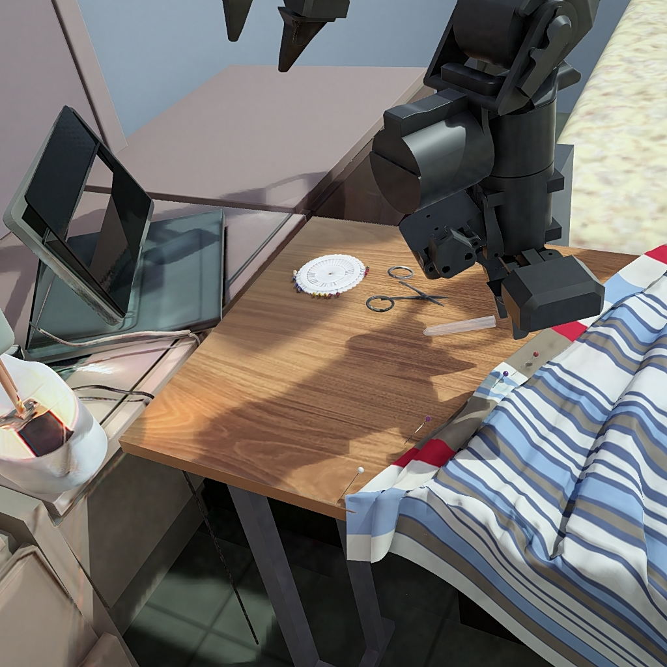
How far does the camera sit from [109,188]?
111.8 centimetres

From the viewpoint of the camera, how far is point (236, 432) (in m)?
0.66

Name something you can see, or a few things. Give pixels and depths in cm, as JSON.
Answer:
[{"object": "thin cable", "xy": [53, 338], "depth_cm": 77.7}, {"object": "translucent plastic cap", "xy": [468, 325], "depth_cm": 70.6}, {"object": "white round pin wheel", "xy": [336, 264], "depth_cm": 83.2}, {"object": "dark cable", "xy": [228, 574], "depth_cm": 92.7}, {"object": "small metal scissors", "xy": [432, 300], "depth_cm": 75.3}]

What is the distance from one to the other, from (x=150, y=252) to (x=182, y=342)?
184 mm

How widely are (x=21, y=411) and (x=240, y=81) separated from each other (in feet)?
3.06

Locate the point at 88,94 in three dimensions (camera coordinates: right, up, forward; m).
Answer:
(-0.375, 0.366, 1.144)

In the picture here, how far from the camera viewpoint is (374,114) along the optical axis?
3.865 ft

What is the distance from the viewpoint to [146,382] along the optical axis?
29.71 inches

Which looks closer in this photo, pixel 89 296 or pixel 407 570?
pixel 89 296

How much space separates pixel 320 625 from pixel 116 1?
3.709 feet

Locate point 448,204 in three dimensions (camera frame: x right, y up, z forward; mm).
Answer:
(86, 96, 561)

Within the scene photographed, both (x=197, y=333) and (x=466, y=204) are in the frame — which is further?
(x=197, y=333)

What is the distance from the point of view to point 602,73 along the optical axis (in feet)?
5.09

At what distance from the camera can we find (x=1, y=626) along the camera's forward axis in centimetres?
62.9

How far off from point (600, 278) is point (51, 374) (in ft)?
1.75

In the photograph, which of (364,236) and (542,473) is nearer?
(542,473)

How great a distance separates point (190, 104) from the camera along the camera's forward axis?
4.393 ft

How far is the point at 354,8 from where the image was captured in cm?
192.6
